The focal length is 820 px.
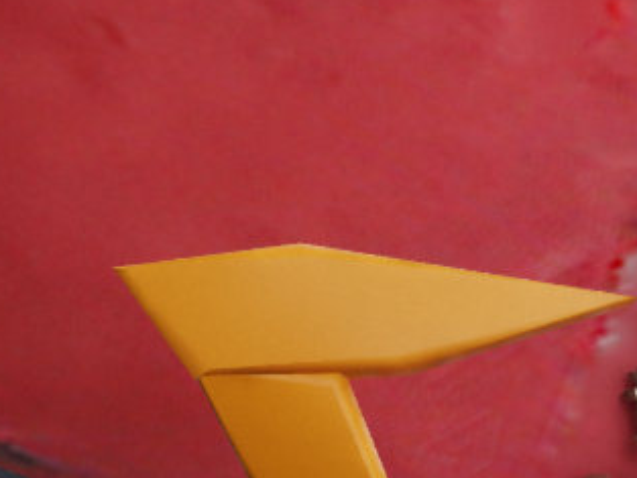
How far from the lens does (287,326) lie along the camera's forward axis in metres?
0.119

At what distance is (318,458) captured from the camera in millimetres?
115

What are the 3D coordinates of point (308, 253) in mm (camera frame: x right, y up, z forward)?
(-1, -3, 123)

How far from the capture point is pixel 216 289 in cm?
12.2

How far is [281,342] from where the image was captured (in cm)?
11.9

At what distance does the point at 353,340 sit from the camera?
11.8 cm

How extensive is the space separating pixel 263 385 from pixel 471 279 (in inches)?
1.34

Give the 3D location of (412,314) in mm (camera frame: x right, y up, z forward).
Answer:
(14, -11, 118)

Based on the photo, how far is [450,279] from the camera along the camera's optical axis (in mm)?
120

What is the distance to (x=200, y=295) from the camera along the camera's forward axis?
4.82 inches

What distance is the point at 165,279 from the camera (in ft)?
0.406

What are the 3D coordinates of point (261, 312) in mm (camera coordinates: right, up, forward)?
(-8, -11, 121)

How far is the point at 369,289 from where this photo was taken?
12.0 cm

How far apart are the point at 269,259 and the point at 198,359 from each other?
18mm
